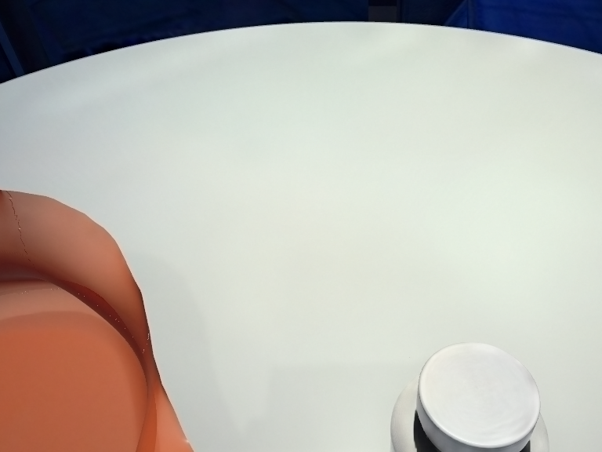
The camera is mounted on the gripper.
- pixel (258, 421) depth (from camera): 28.7 cm
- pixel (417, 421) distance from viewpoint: 20.1 cm
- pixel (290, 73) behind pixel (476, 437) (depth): 37.7 cm
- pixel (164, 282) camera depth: 36.2 cm
